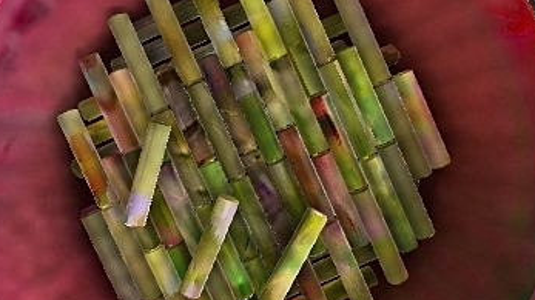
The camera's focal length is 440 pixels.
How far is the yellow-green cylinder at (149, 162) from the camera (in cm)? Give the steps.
Actual span ≈ 3.7 cm
Opposite edges: (132, 227), (160, 121)
Span in pixels = sqrt((160 - 132)^2 + (227 - 121)^2) = 110 px
Distance = focal length * actual span / span in pixels = 440 * 3.7 / 110 = 14.8 cm
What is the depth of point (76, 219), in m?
0.16
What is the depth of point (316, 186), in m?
0.15
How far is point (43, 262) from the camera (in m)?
0.15
